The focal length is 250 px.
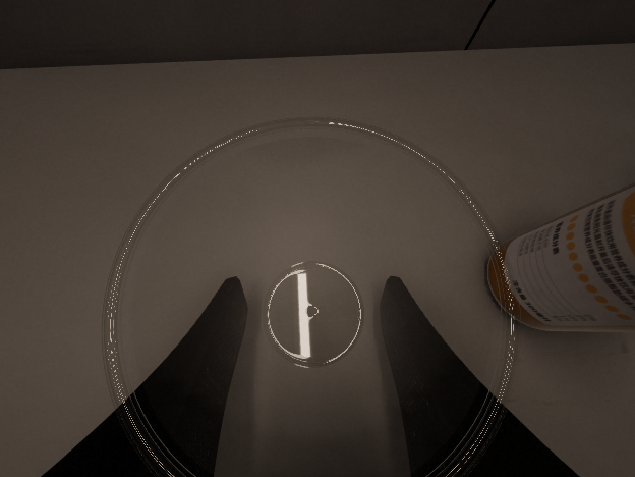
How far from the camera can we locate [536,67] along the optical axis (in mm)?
198

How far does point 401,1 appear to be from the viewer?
17.2cm

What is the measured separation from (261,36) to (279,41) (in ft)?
0.045

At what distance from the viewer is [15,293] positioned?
134mm

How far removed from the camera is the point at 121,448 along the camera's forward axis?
2.06 inches

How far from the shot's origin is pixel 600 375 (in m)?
0.125

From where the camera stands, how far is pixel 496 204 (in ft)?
0.513

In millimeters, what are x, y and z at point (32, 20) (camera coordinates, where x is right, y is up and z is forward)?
(-193, 147, 168)

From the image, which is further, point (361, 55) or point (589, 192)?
point (361, 55)

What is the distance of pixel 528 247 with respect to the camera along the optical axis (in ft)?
0.370

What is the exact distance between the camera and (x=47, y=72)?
0.189m

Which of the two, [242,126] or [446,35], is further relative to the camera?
[446,35]

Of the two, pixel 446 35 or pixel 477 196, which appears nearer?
pixel 477 196

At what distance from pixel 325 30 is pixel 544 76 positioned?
0.567 ft

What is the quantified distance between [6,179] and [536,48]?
0.398 metres

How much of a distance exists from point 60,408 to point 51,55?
244 mm

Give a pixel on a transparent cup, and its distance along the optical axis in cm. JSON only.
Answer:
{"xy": [248, 334], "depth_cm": 10.0}

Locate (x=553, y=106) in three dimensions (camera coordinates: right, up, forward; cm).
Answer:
(17.3, 9.6, 18.4)
